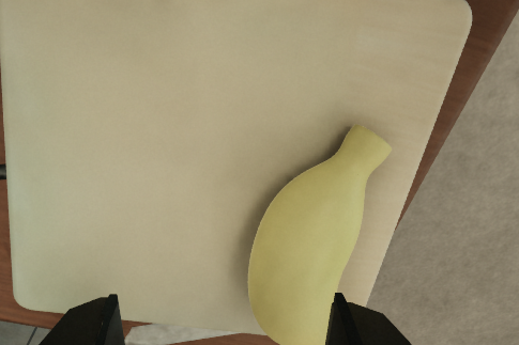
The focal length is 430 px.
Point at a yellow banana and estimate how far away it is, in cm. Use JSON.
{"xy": [295, 276], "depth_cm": 13.9}
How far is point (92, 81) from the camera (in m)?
0.140
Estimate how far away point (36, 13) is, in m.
0.130
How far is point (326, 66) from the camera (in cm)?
13.9
